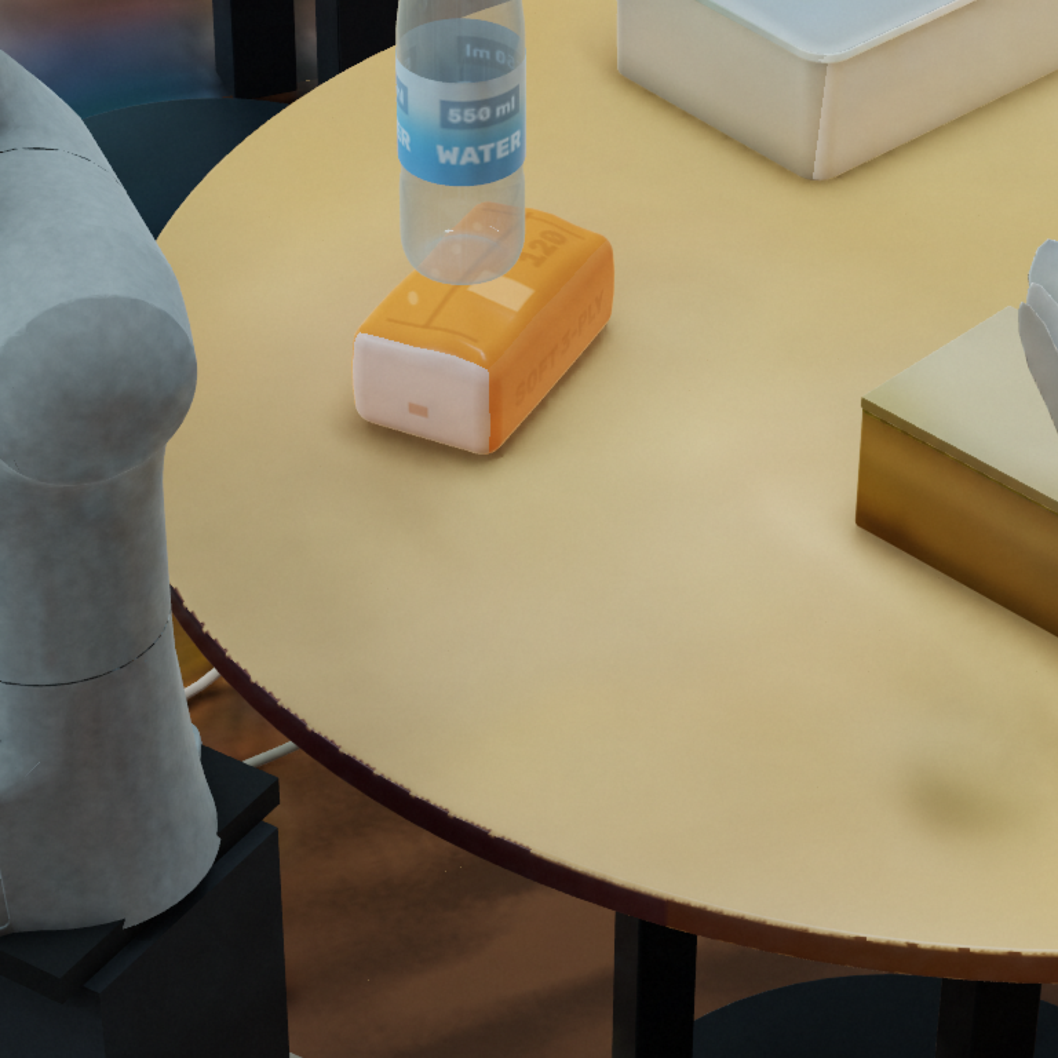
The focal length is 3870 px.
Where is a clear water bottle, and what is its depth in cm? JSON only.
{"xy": [448, 80], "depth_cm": 198.3}
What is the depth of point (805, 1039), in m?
2.85
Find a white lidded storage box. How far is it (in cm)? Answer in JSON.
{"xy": [717, 80], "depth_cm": 246.2}
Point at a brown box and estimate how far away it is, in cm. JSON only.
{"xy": [941, 525], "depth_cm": 209.5}
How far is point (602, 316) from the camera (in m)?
2.27
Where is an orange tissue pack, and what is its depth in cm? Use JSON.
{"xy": [460, 346], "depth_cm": 215.3}
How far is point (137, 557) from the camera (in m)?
1.73
